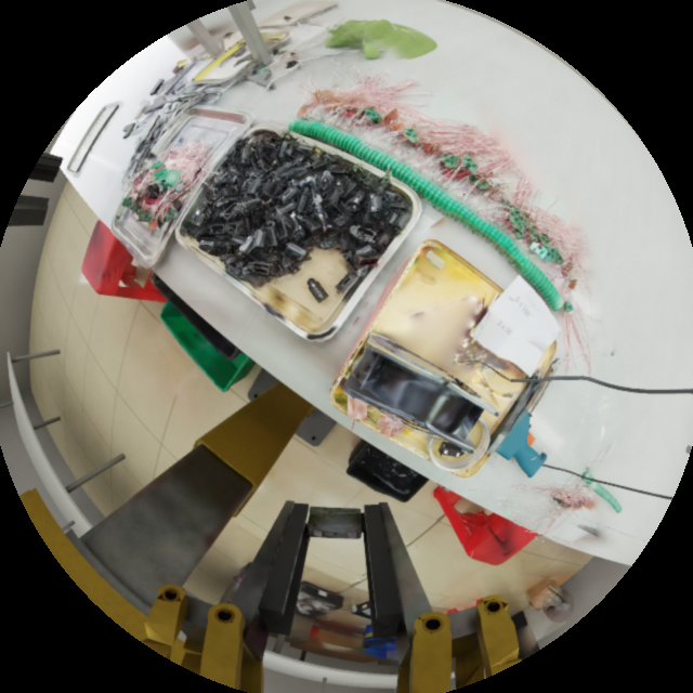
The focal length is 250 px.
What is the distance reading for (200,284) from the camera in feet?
1.183

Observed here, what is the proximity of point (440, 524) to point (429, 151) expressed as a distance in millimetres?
1730

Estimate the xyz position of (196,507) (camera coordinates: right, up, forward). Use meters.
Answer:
(-0.241, -0.259, 0.289)

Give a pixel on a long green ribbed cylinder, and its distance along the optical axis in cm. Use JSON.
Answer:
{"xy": [447, 167], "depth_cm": 27.3}

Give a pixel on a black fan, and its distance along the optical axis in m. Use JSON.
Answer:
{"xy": [413, 386], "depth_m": 0.168}

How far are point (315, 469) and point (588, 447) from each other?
1.206 m

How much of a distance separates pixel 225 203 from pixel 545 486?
76.6 cm

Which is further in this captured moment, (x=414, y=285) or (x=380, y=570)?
(x=414, y=285)

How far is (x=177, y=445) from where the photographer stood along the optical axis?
1311 mm

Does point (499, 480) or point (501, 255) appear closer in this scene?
point (501, 255)

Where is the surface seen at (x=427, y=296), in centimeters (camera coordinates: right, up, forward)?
(9.2, 5.8, 27.0)

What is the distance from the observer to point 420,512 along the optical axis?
3.889 ft

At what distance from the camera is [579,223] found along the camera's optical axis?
27.5 cm

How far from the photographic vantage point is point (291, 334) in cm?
35.4

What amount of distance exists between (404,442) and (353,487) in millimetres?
1116

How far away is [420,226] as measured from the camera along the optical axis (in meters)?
0.316

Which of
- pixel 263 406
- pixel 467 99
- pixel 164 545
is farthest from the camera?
pixel 263 406

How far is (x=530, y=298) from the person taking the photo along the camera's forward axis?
0.244 metres

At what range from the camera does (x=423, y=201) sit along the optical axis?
311mm
